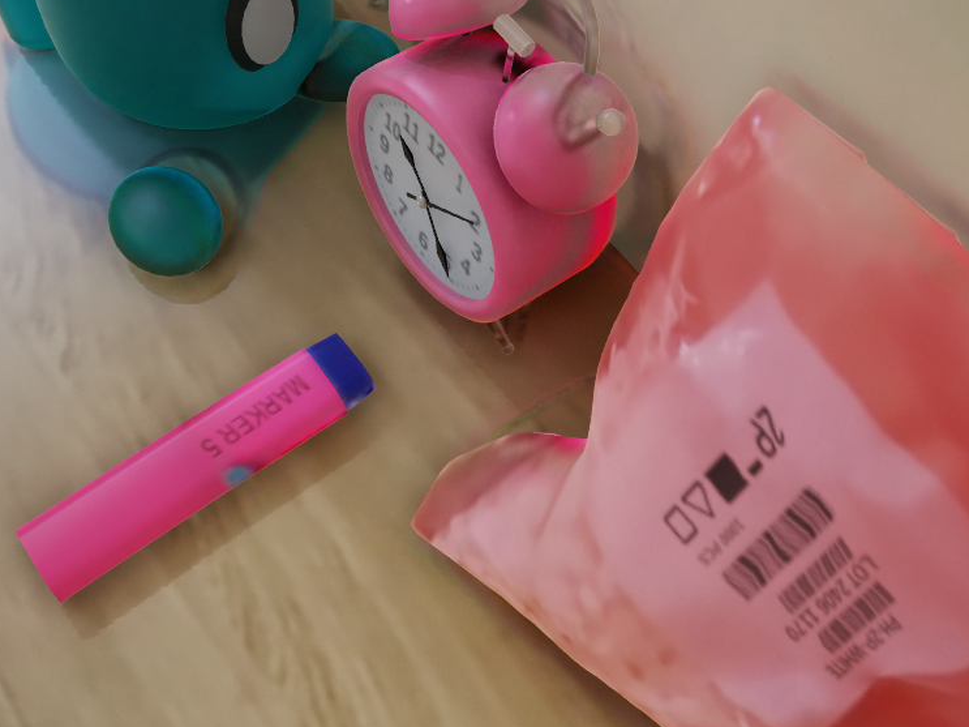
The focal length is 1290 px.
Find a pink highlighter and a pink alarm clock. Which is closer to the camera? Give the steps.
Pink highlighter: at (210, 436), depth ≈ 38.9 cm
Pink alarm clock: at (549, 158), depth ≈ 33.2 cm
Comparison: 33.2 < 38.9
Answer: pink alarm clock
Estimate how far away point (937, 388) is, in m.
0.260
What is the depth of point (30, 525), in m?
0.376
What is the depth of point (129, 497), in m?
0.379
